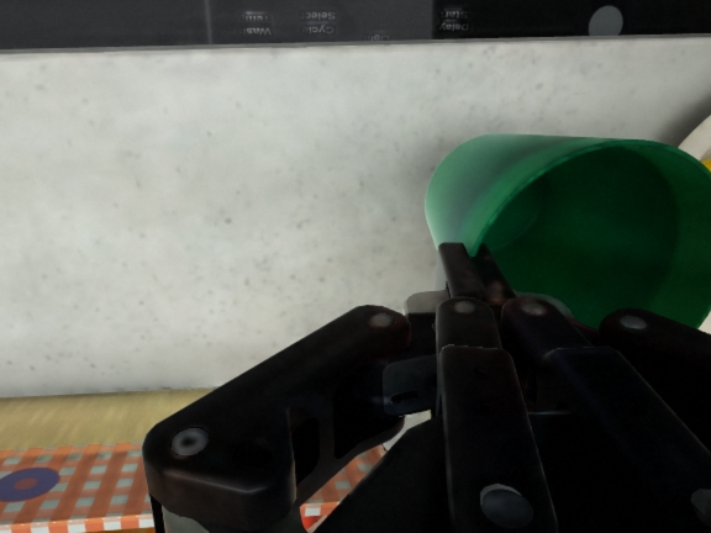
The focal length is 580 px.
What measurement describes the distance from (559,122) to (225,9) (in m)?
0.16

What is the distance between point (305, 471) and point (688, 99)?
254mm

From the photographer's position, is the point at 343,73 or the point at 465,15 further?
the point at 465,15

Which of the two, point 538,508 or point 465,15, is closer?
point 538,508

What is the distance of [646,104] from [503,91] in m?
0.07

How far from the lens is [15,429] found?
23.0cm

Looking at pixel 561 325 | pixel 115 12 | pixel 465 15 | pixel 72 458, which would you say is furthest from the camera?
pixel 465 15

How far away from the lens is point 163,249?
25.0 cm

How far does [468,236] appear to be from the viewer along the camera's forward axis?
162 mm

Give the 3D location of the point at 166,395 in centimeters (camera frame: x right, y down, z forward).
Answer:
(-9.0, 6.1, 27.2)

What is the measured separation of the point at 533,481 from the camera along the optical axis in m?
0.07

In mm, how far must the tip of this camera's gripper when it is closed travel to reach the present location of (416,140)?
100

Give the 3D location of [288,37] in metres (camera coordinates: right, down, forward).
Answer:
(-0.033, -0.112, 0.283)

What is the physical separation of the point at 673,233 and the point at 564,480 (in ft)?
0.43

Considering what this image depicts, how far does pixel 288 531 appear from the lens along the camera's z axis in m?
0.08

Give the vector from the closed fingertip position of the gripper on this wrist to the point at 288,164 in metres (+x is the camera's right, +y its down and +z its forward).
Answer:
(-0.059, -0.046, 0.075)

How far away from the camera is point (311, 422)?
10.6 centimetres

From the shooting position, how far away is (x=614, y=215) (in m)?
0.21

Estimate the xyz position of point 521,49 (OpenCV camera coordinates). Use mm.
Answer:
(69, -90, 245)

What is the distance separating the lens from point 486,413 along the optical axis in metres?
0.09

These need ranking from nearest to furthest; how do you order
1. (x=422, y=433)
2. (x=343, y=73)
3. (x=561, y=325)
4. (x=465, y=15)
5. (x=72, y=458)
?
1. (x=422, y=433)
2. (x=561, y=325)
3. (x=72, y=458)
4. (x=343, y=73)
5. (x=465, y=15)

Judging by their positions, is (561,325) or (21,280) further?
(21,280)

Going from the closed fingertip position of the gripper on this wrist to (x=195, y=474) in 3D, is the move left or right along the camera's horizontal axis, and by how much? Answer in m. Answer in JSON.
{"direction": "left", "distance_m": 0.052}

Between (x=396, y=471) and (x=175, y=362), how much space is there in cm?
21.1

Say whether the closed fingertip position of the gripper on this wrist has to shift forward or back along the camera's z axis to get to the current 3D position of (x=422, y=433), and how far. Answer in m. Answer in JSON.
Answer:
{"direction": "back", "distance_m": 0.078}

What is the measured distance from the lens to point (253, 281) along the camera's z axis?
265mm

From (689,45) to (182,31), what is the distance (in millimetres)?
228
